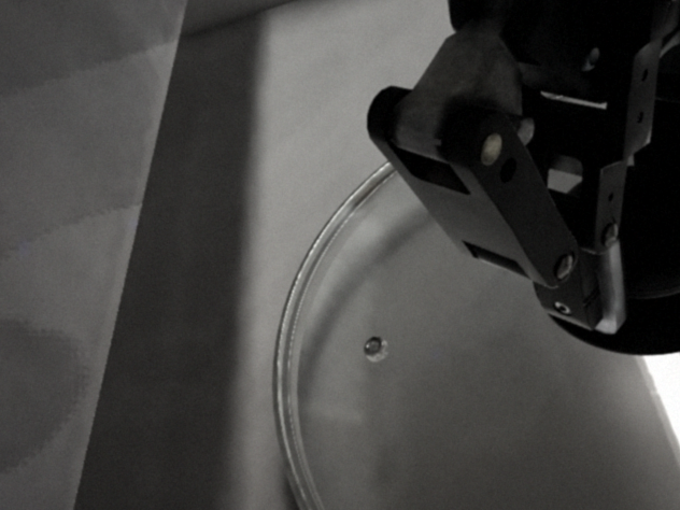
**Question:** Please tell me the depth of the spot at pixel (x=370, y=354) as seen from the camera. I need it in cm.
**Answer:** 24.3

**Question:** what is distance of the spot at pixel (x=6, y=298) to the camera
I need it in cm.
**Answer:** 10.4

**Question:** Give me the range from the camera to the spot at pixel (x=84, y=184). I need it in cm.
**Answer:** 13.3

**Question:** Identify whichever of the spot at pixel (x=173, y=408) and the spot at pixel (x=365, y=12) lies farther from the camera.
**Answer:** spot at pixel (x=365, y=12)

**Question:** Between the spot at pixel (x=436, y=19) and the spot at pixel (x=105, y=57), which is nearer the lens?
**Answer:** spot at pixel (x=105, y=57)

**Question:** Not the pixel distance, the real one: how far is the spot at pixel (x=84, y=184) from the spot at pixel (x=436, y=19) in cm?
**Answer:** 36.1

